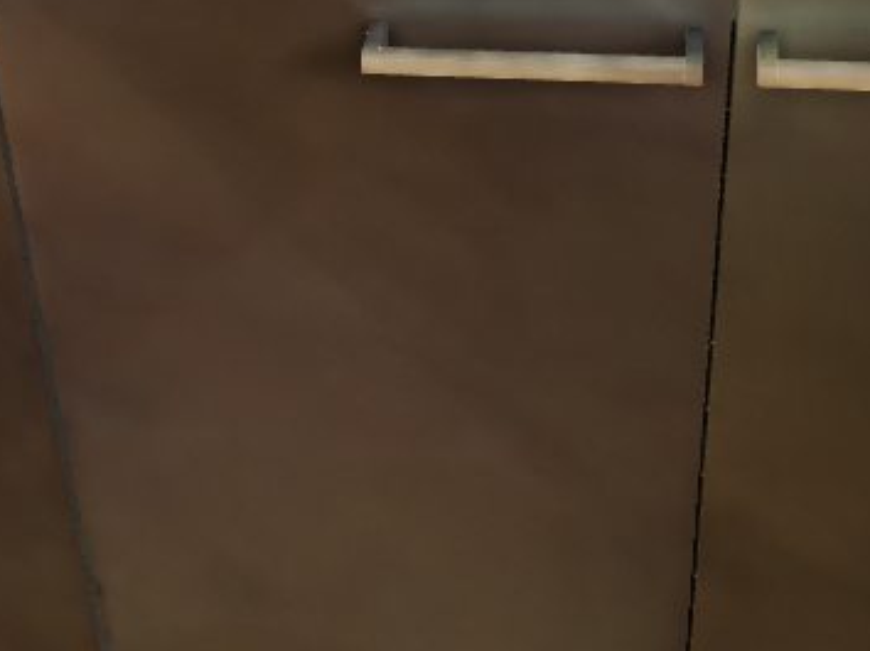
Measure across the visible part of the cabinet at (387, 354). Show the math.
Actual span ≈ 39.9 cm
Edge pixels: (47, 344), (707, 364)
Apparent span = √((707 - 47)² + (364 - 344)²) = 660 px
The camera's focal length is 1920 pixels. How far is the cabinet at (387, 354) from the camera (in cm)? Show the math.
Distance = focal length × actual span / apparent span = 1920 × 39.9 / 660 = 116.1 cm
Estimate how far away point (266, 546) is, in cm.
126.3
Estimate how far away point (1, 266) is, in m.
1.16
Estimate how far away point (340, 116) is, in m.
1.05
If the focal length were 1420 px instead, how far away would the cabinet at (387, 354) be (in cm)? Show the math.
Distance = focal length × actual span / apparent span = 1420 × 39.9 / 660 = 85.8 cm
